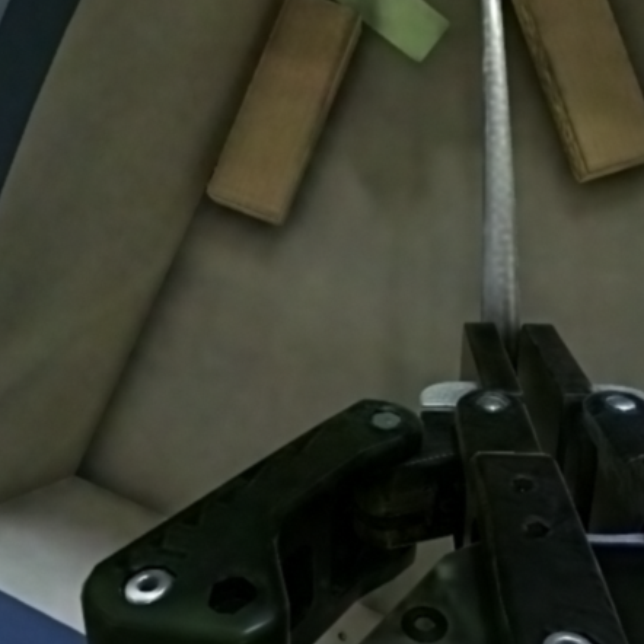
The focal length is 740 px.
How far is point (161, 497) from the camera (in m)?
0.243
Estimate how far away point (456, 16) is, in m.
0.259
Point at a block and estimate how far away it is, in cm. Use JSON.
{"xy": [595, 77], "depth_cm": 24.1}
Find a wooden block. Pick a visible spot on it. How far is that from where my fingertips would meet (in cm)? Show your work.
Where the fingertips would meet: pixel (503, 362), depth ~ 17.0 cm
Wooden block: pixel (262, 126), depth ~ 24.1 cm
Forward = object depth - fingertip depth = 24.1 - 17.0 = 7.1 cm
Right of the fingertips ~ -6.4 cm
Down from the fingertips ~ -7.0 cm
Distance = sqrt(forward**2 + right**2 + down**2) = sqrt(7.1**2 + (-6.4)**2 + (-7.0)**2) = 11.8 cm
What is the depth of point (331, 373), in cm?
24.6
